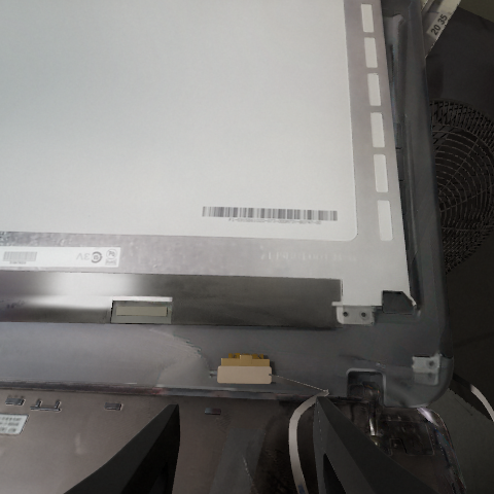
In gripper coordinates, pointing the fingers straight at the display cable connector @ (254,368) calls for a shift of 0.1 inches right and 0.6 inches down.
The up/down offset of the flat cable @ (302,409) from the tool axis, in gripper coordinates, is 1.0 inches down.
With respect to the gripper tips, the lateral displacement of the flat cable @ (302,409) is 0.8 inches right.
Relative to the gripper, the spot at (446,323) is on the right.
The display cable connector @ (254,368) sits 1.7 inches from the gripper's fingertips.
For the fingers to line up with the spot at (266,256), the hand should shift 0.3 inches right.
